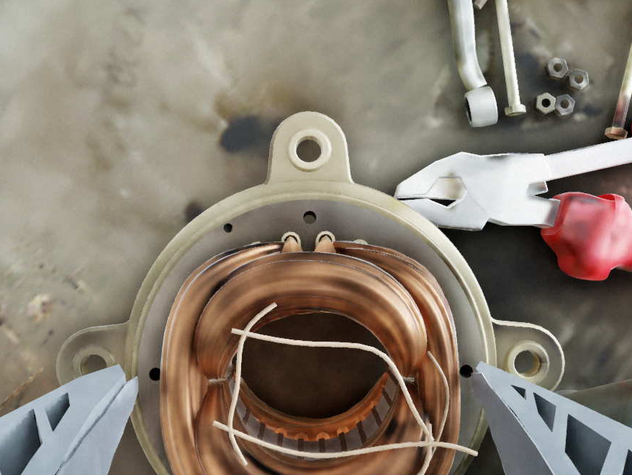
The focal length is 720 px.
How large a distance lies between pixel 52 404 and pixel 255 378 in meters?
0.09

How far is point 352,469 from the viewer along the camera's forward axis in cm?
16.2

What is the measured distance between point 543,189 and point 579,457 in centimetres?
10.3

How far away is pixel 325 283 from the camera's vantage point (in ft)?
0.53

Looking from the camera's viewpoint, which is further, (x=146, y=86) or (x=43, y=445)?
(x=146, y=86)

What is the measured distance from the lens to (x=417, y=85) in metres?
0.23

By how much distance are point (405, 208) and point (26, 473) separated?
0.390ft

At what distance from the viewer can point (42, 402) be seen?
14.6cm

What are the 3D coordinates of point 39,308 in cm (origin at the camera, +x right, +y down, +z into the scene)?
(-9.0, 2.3, 23.2)

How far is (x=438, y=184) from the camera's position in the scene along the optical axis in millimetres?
219

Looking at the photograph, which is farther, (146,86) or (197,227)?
(146,86)

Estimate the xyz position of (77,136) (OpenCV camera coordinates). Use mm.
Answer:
(-78, -33, 233)

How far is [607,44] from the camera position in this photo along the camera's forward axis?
237mm

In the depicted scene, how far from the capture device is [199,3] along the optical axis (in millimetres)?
235

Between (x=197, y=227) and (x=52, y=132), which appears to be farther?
(x=52, y=132)

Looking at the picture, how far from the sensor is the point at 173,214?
0.765 ft

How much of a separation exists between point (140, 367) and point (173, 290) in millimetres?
22
